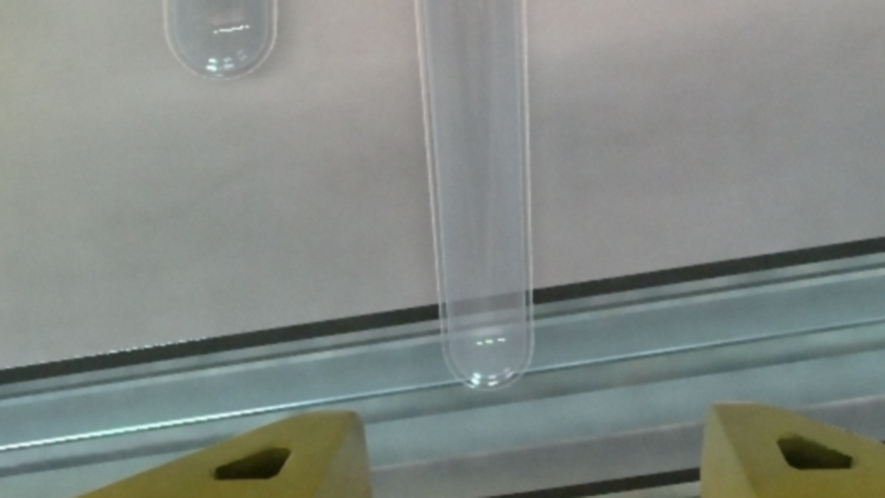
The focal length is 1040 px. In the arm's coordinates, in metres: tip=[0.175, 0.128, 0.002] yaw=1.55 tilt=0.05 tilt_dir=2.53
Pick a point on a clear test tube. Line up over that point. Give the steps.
Clear test tube: pixel (460, 14)
Spot straight below the gripper: (522, 198)
Offset right in the picture ≈ -0.007 m
Offset up in the picture ≈ 0.027 m
Picture right, in the arm's axes = (cos(yaw), sin(yaw)) = (cos(1.55), sin(1.55)) = (0.021, 1.000)
Picture up, in the arm's axes = (-sin(yaw), cos(yaw)) = (-1.000, 0.021)
Move = offset right × picture right + offset up × picture up = -0.007 × (0.021, 1.000) + 0.027 × (-1.000, 0.021) = (-0.027, -0.006) m
Goal = tip + move = (0.175, 0.128) + (-0.027, -0.006) = (0.148, 0.122) m
Length of the move = √((-0.027)² + (-0.006)²) = 0.028 m
Already lined up (within 0.02 m)? 0.028 ≥ 0.02, so no
